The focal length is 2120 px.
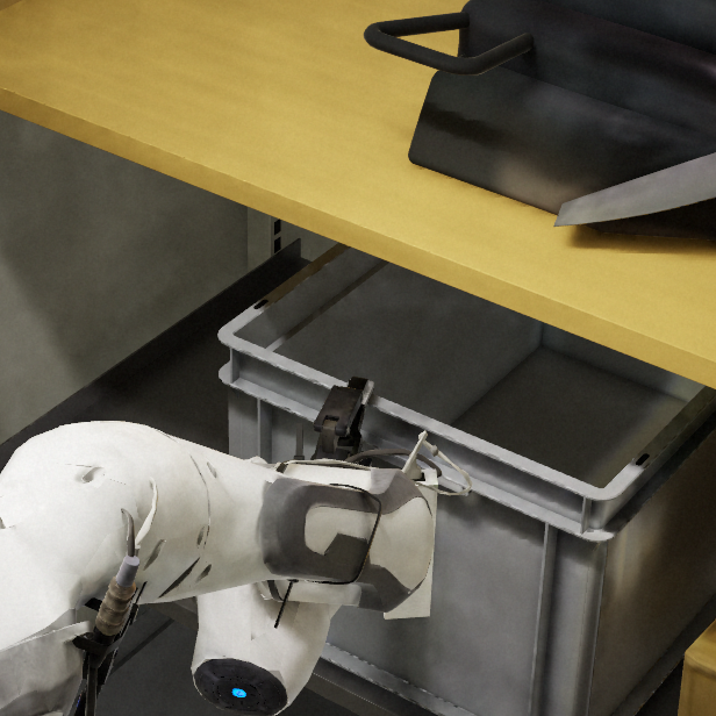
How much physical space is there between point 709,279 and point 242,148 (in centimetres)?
41.1

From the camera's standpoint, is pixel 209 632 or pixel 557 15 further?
pixel 557 15

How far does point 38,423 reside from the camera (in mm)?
2243

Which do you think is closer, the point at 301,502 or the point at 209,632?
the point at 301,502

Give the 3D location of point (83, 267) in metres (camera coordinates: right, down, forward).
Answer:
(-0.295, -0.097, 2.276)

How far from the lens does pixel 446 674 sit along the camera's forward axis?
1.899m

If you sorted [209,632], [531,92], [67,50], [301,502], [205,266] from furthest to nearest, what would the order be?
[205,266], [67,50], [531,92], [209,632], [301,502]

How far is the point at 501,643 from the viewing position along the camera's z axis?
183.7cm

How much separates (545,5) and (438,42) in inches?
8.56

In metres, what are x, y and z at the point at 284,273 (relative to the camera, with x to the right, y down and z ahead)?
(-0.089, -0.101, 2.540)

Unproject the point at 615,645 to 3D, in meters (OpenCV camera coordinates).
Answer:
(0.225, 0.251, 1.850)

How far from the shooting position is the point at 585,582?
1.744 metres

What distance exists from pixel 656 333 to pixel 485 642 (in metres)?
0.416

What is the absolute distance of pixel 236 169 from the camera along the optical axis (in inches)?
68.24

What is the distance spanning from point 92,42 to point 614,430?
72.7 centimetres

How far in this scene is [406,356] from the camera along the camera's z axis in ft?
7.006

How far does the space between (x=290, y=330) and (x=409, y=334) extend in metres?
0.225

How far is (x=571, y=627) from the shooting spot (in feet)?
5.832

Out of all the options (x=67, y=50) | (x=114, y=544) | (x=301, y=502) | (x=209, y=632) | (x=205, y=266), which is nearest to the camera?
(x=114, y=544)

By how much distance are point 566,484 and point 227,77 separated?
1.587 feet

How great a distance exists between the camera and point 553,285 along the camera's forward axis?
5.241 ft

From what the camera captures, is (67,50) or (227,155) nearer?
(227,155)

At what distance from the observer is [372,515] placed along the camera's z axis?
142.1cm
